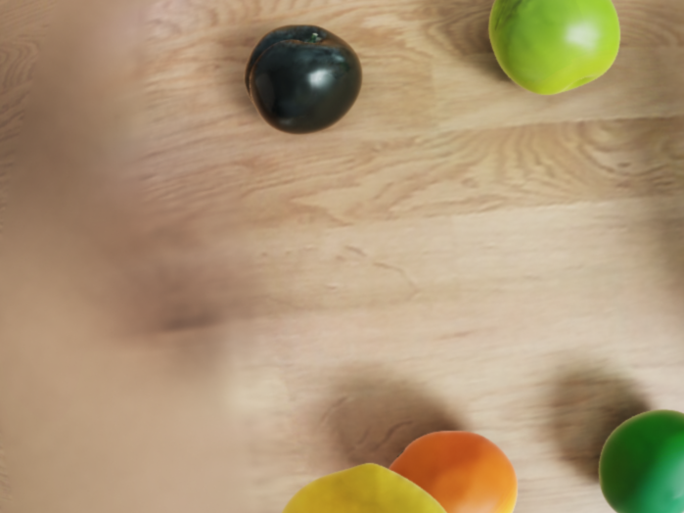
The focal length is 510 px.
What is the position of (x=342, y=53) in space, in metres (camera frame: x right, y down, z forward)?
(-0.001, -0.109, 0.257)

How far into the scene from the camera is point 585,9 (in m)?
0.21

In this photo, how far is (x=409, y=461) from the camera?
235 millimetres

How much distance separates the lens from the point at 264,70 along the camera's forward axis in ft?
0.83

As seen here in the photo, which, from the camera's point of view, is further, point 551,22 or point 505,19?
point 505,19

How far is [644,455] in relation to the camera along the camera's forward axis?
0.21 metres

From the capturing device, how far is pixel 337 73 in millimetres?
254

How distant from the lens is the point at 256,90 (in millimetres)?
261

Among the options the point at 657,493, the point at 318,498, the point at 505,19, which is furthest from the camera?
the point at 505,19

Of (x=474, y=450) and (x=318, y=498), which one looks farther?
(x=474, y=450)

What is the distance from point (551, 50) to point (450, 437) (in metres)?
0.20

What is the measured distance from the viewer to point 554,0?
217 millimetres

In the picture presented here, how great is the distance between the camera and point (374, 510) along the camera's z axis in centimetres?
13.8

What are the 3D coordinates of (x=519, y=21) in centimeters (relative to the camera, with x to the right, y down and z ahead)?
(9.1, -12.3, 23.2)

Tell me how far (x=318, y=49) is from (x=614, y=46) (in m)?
0.16

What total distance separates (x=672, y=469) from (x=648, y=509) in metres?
0.03
